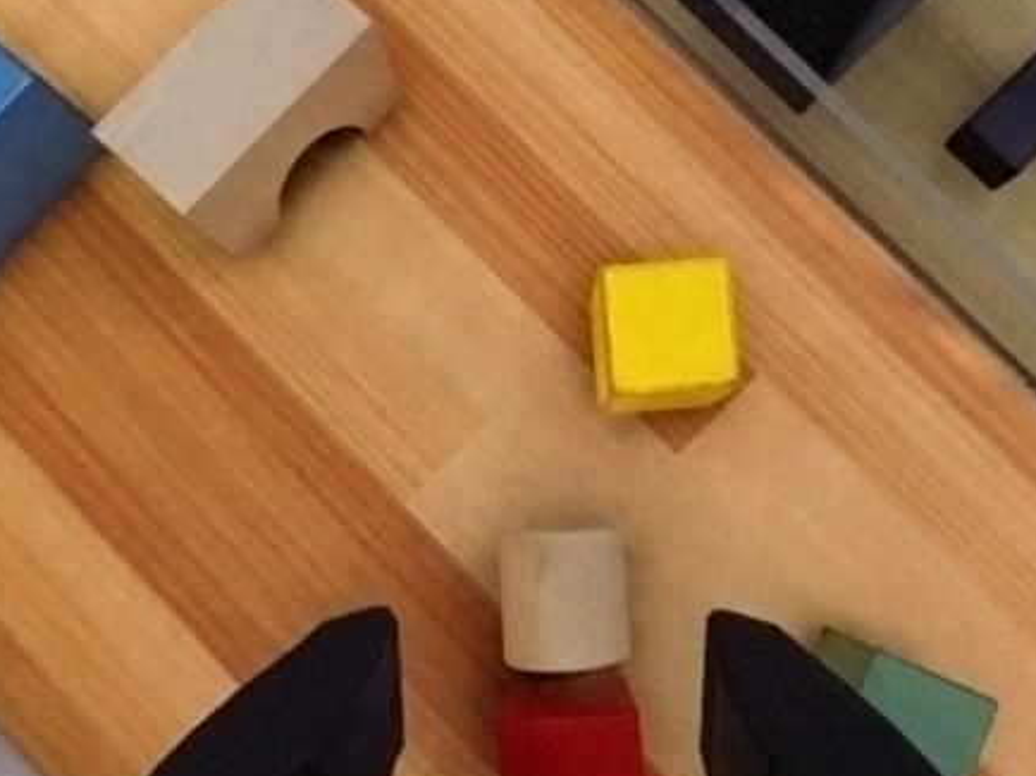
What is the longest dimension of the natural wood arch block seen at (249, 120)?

6.2 cm or so.

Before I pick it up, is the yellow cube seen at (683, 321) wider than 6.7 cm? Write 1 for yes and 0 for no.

0

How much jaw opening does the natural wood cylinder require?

About 2.8 cm across.

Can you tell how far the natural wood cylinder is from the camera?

14.1 cm from the camera.

